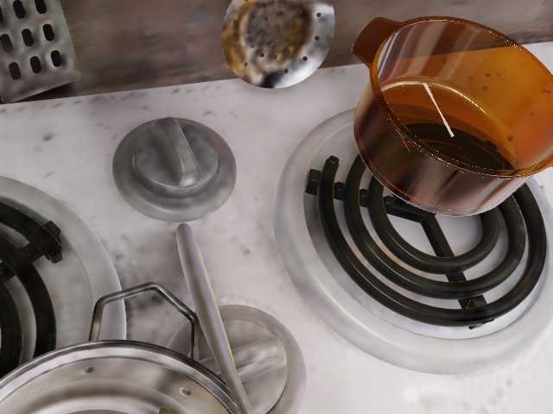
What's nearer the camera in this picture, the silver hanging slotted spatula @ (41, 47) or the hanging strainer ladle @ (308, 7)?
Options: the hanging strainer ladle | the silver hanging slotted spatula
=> the silver hanging slotted spatula
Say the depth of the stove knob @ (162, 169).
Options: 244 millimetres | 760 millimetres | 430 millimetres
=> 244 millimetres
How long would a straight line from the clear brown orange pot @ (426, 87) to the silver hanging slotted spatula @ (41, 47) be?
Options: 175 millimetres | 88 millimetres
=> 175 millimetres
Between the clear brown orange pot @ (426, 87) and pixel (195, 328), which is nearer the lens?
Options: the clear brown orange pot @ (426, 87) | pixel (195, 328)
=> pixel (195, 328)
